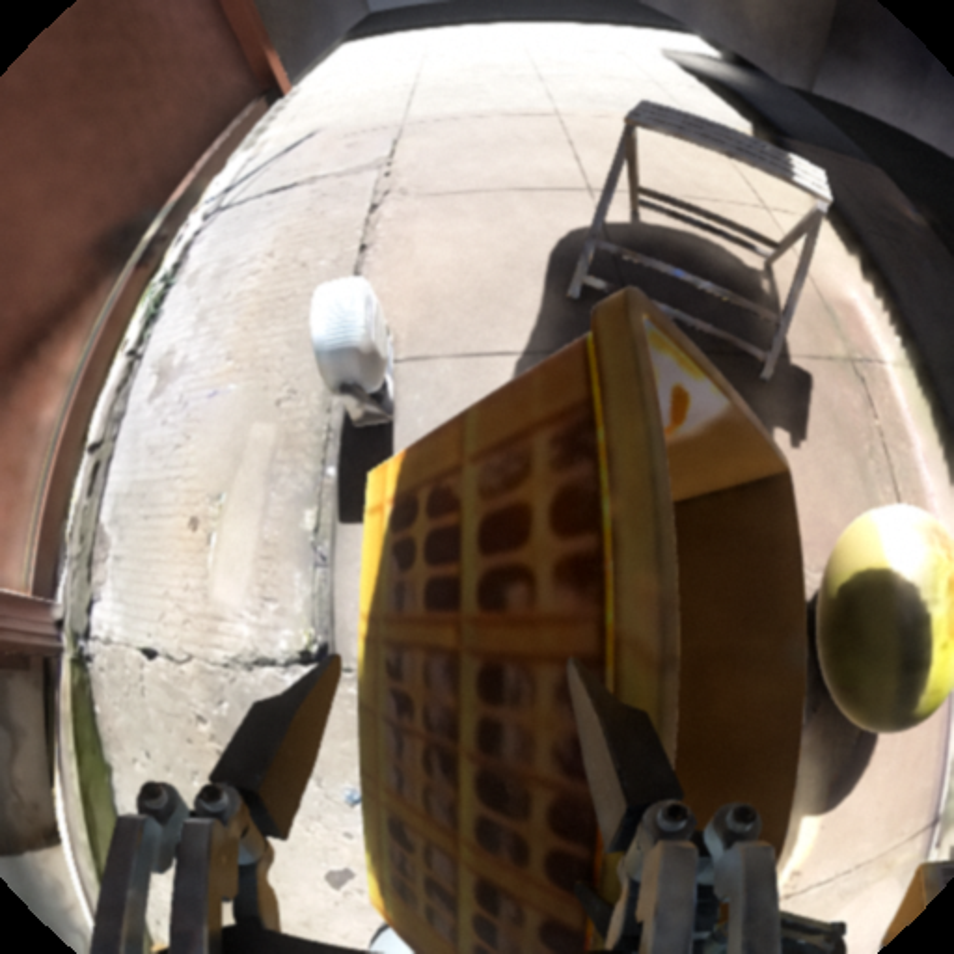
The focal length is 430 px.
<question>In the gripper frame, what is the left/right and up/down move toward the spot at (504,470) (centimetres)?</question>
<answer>Right: 2.1 cm and up: 3.4 cm.</answer>
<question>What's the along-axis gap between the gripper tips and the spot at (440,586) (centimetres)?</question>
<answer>12.3 cm.</answer>
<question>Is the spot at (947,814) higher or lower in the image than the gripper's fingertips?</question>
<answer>Lower.</answer>
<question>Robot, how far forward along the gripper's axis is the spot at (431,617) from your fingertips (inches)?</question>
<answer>4.7 in.</answer>
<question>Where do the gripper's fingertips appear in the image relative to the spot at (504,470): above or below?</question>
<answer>Below.</answer>
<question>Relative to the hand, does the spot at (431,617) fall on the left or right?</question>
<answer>Left.</answer>
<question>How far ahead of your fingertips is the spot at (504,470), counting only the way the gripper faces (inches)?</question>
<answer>4.4 in.</answer>
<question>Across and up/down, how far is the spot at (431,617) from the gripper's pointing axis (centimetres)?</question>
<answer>Left: 2.1 cm and down: 6.0 cm.</answer>
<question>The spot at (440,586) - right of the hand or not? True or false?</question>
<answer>False.</answer>
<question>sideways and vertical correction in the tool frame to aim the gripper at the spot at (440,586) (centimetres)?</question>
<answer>Left: 1.5 cm and down: 3.9 cm.</answer>
